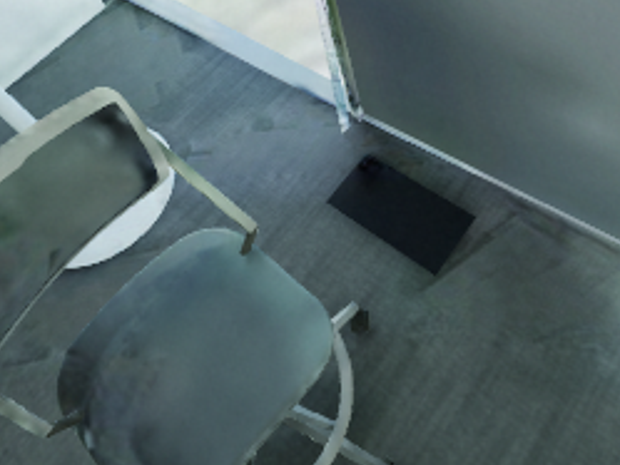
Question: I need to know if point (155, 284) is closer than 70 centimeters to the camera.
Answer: no

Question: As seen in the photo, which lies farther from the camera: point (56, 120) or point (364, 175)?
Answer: point (364, 175)

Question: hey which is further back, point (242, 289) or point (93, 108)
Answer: point (242, 289)

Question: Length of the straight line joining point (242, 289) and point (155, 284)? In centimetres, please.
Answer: about 19.2 centimeters

